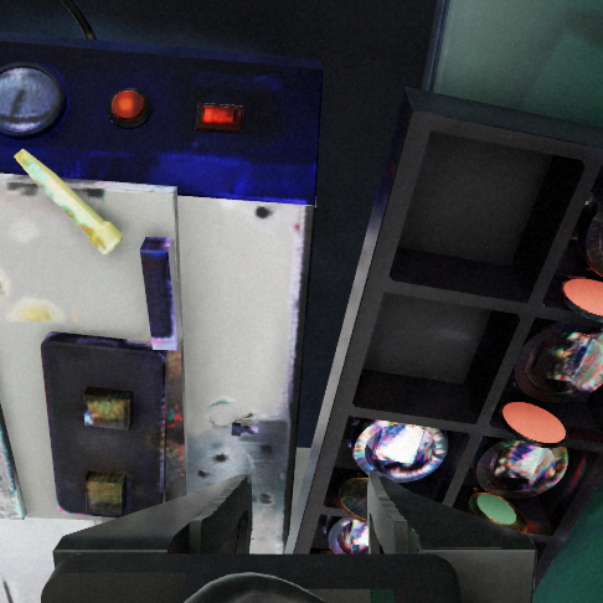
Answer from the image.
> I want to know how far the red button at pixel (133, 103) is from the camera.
Approximately 367 millimetres
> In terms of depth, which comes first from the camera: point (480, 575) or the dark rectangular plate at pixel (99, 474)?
Point (480, 575)
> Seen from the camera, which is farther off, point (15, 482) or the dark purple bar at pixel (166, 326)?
Point (15, 482)
